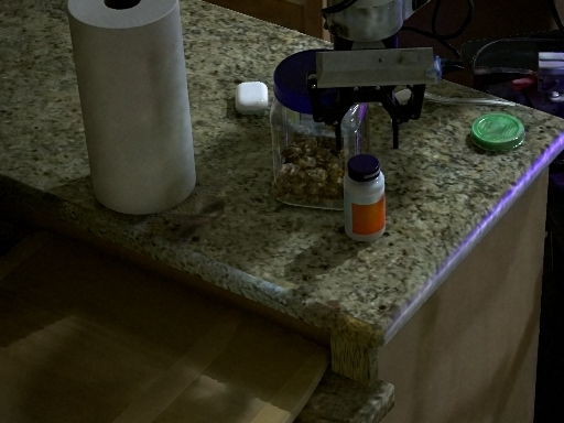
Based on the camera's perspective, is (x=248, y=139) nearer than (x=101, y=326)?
No

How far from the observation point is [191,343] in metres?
2.295

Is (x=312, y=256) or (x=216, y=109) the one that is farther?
(x=216, y=109)

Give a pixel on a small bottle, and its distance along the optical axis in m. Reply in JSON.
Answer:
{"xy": [364, 212], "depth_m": 2.263}

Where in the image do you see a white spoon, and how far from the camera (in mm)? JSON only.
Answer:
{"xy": [484, 101], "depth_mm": 2516}

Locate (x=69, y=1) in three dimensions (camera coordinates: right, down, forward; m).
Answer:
(-0.258, -0.255, 2.236)

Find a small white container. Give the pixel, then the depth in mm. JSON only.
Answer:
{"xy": [249, 102], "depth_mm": 2510}

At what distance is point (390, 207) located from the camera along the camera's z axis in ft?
7.700

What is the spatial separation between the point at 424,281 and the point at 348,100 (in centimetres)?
24.5

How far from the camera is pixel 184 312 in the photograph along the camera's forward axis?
7.684ft

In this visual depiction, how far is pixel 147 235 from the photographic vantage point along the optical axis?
7.631 feet

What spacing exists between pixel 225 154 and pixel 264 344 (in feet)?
0.975

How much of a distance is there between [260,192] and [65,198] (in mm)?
254

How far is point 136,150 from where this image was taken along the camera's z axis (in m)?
2.293

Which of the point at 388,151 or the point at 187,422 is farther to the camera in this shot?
the point at 388,151

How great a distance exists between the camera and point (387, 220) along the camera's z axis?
232.6 cm

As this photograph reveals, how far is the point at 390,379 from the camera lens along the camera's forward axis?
229.8cm

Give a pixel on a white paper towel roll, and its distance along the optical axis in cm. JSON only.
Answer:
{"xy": [126, 68], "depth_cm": 221.9}

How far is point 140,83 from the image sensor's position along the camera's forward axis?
7.329ft

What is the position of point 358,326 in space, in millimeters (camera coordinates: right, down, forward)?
(91, 136, 2176)

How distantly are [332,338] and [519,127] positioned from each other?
1.394 ft
